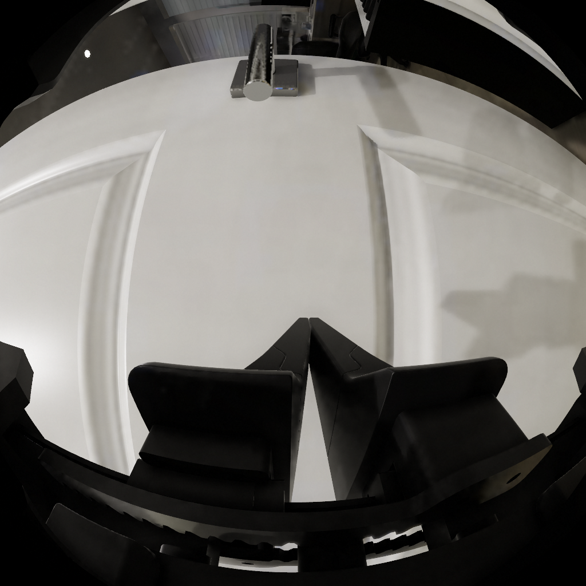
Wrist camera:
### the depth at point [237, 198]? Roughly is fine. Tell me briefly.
Close to 17 centimeters.

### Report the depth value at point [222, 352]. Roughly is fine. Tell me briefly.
The depth is 16 centimeters.

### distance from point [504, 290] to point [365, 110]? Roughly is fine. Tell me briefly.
The distance is about 21 centimeters.

